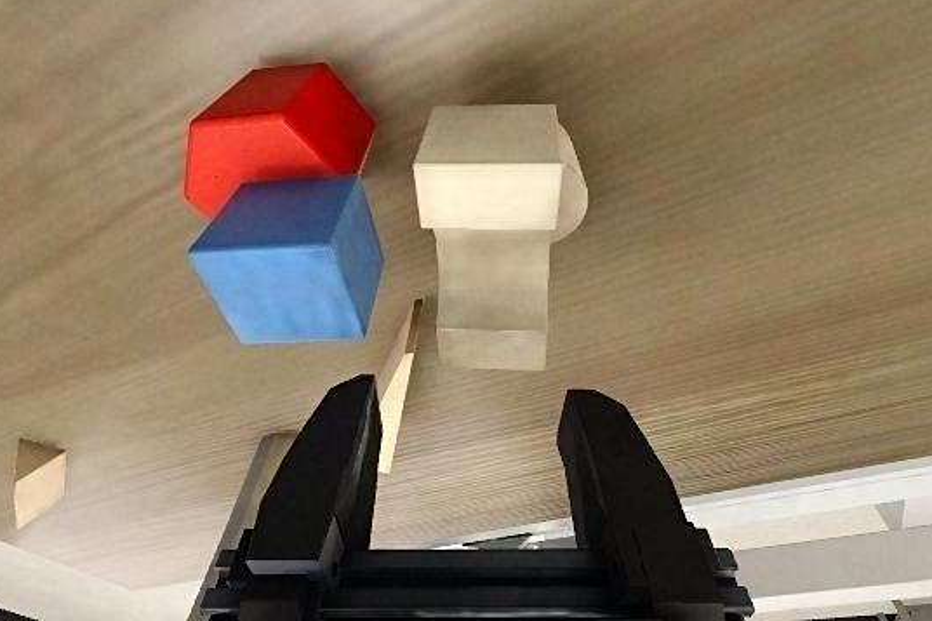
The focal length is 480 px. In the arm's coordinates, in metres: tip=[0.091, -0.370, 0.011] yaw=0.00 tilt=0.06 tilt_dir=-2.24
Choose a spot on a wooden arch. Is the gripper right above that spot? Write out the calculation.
Wooden arch: pixel (487, 209)
Where the gripper would land: (476, 249)
Error right in the image: about 0.002 m
Error up in the image: about 0.056 m
Image right, in the arm's axes = (cos(yaw), sin(yaw)) = (cos(0.00), sin(0.00)) = (1.000, 0.000)
Image up, in the arm's axes = (-sin(yaw), cos(yaw)) = (0.000, 1.000)
Move = error right * image right + error up * image up = 0.002 * (1.000, 0.000) + 0.056 * (0.000, 1.000) = (0.002, 0.056) m
New position = tip + move = (0.091, -0.370) + (0.002, 0.056) = (0.093, -0.314) m
Distance to move = sqrt(0.002^2 + 0.056^2) = 0.056 m
Lined up (within 0.02 m)? 0.056 >= 0.02, so no
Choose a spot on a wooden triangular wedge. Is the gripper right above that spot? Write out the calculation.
Wooden triangular wedge: pixel (390, 392)
Where the gripper would land: (476, 249)
Error right in the image: about -0.032 m
Error up in the image: about -0.049 m
Image right, in the arm's axes = (cos(yaw), sin(yaw)) = (cos(0.00), sin(0.00)) = (1.000, 0.000)
Image up, in the arm's axes = (-sin(yaw), cos(yaw)) = (0.000, 1.000)
Move = error right * image right + error up * image up = -0.032 * (1.000, 0.000) + (-0.049) * (0.000, 1.000) = (-0.032, -0.049) m
New position = tip + move = (0.091, -0.370) + (-0.032, -0.049) = (0.059, -0.419) m
Distance to move = sqrt((-0.032)^2 + (-0.049)^2) = 0.059 m
Lined up (within 0.02 m)? 0.059 >= 0.02, so no
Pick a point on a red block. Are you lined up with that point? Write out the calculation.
Red block: pixel (279, 133)
Where the gripper would land: (476, 249)
Error right in the image: about -0.046 m
Error up in the image: about 0.062 m
Image right, in the arm's axes = (cos(yaw), sin(yaw)) = (cos(0.00), sin(0.00)) = (1.000, 0.000)
Image up, in the arm's axes = (-sin(yaw), cos(yaw)) = (0.000, 1.000)
Move = error right * image right + error up * image up = -0.046 * (1.000, 0.000) + 0.062 * (0.000, 1.000) = (-0.046, 0.062) m
New position = tip + move = (0.091, -0.370) + (-0.046, 0.062) = (0.045, -0.308) m
Distance to move = sqrt((-0.046)^2 + 0.062^2) = 0.077 m
Lined up (within 0.02 m)? 0.077 >= 0.02, so no
